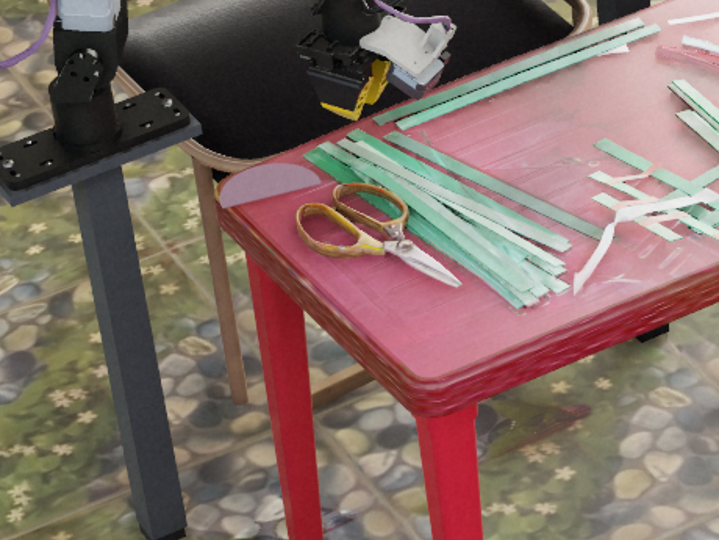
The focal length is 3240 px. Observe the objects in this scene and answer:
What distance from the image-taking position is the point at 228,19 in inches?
148.95

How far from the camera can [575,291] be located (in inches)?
116.09

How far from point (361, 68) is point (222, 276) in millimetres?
561

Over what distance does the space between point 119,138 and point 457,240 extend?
1.281 ft

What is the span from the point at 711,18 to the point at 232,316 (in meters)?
0.669

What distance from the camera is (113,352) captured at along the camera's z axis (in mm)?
3358

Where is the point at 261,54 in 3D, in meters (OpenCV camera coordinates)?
(-0.112, -0.247, 3.712)

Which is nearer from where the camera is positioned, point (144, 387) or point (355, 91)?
point (355, 91)

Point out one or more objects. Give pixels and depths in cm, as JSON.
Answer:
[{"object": "scissors", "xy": [402, 246], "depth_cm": 301.8}, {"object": "green strip", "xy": [427, 185], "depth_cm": 310.7}, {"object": "flat semicircle", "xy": [250, 180], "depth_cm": 316.0}]

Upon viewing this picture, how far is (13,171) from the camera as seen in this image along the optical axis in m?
3.184

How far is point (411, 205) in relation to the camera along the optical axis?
308.0 cm

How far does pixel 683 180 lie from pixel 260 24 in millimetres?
835

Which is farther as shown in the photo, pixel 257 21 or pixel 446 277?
pixel 257 21

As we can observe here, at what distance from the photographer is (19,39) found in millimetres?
4413

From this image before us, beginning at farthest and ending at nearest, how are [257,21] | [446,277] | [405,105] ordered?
[257,21], [405,105], [446,277]

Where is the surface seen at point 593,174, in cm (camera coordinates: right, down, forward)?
(22.1, -9.0, 307.7)

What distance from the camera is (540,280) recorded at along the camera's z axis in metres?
2.973

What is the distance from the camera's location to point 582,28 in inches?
142.21
